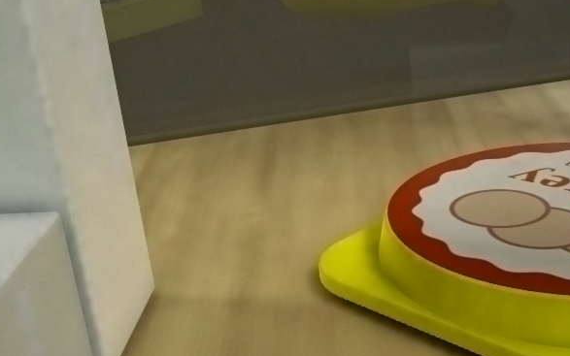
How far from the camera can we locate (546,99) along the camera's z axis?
0.994 ft

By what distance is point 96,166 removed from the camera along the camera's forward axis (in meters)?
0.169

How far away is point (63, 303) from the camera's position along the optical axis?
0.154 m

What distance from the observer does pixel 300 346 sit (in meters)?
0.177

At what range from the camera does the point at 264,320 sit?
0.188 metres

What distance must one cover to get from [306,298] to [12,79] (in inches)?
3.32

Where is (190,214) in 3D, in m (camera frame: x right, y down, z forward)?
(-0.027, 0.011, 0.245)

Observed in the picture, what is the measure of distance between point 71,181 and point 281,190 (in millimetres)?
105

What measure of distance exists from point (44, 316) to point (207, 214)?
101 millimetres

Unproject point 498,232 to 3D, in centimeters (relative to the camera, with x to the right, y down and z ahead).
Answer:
(4.4, 1.1, 18.1)

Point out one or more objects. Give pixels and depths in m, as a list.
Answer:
- turkey lunch meat package (552, 291): 0.157 m

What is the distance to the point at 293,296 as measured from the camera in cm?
19.7

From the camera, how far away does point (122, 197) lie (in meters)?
0.184

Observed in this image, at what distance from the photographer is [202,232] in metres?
0.233
